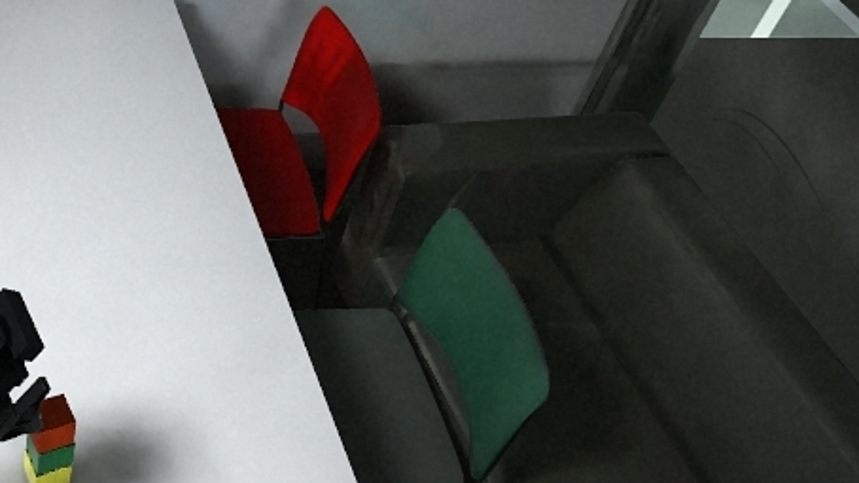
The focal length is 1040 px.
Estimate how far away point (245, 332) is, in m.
1.767
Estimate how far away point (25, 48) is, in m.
2.155
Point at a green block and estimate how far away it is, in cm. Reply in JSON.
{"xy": [67, 451], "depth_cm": 142.6}
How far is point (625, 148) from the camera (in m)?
2.610
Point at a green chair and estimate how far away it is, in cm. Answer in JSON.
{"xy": [403, 429], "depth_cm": 209.0}
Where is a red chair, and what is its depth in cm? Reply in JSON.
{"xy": [343, 69], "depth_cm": 244.1}
